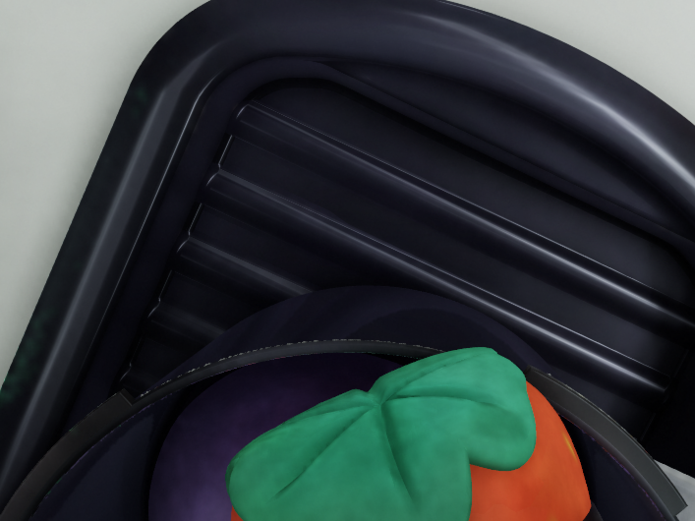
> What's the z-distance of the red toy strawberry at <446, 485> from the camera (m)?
0.097 metres
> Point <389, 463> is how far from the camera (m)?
0.100 metres
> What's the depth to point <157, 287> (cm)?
20.5 centimetres
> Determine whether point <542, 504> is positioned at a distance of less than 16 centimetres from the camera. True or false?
True
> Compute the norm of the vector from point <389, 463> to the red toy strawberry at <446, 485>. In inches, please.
0.3 inches
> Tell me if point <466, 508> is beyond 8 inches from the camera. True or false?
False
